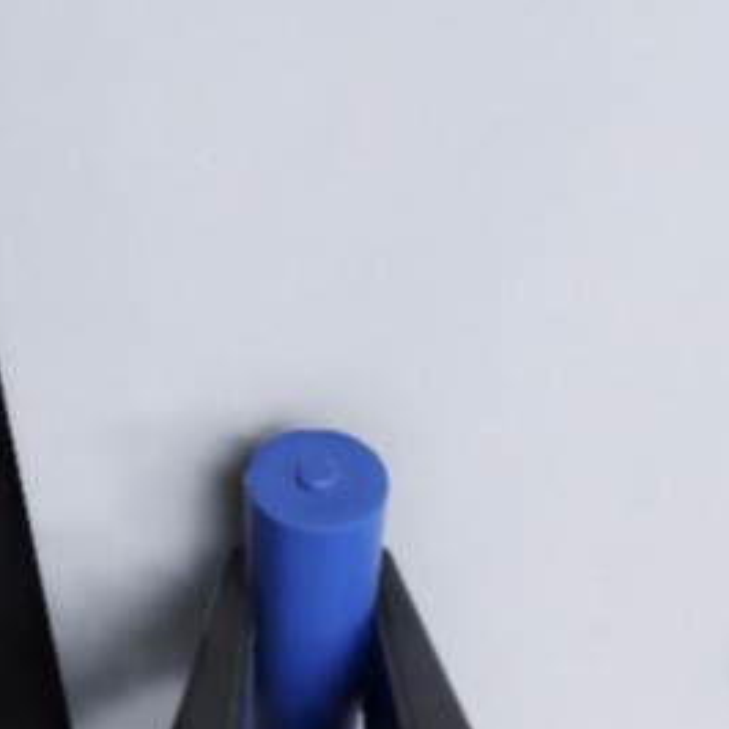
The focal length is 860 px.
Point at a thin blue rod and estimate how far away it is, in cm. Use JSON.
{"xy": [291, 533], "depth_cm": 8.3}
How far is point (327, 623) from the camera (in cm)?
9.1
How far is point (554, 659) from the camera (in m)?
0.126
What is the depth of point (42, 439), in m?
0.100
